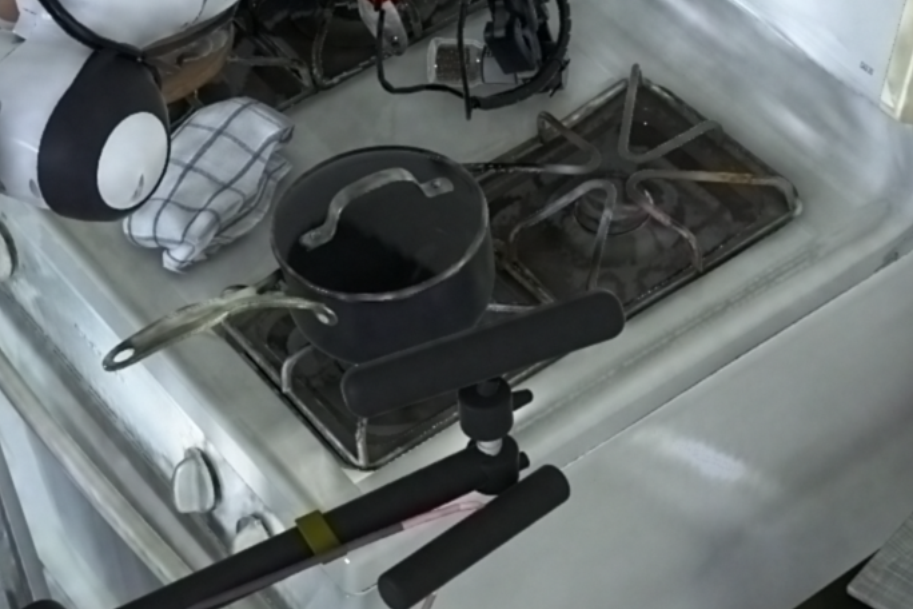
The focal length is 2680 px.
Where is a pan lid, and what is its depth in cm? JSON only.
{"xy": [413, 246], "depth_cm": 200.9}
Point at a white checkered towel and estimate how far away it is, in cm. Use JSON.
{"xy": [219, 146], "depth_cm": 223.0}
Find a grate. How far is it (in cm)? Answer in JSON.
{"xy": [653, 299], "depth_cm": 211.5}
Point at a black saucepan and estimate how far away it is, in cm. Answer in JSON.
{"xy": [353, 341], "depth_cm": 202.0}
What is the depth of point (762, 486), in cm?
220.5
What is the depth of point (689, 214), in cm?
222.0
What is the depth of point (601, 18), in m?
2.386
